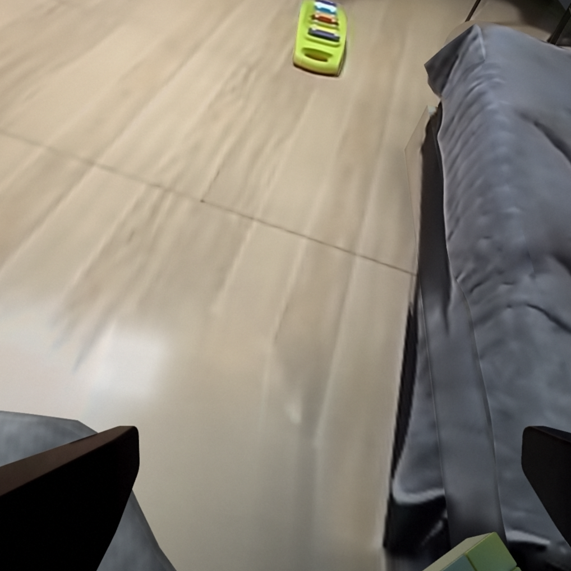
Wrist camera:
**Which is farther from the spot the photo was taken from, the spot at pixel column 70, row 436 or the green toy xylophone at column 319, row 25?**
The green toy xylophone at column 319, row 25 is the farther one.

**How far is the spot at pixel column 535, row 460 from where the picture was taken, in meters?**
Close to 0.093 m.

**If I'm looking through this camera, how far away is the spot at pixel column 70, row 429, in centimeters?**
Around 34.6 cm.

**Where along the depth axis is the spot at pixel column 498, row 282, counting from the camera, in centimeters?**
That's 64.0 cm.

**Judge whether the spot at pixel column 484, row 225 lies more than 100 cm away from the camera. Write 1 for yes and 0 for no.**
0

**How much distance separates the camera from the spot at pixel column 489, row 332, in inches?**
24.2 in, roughly.

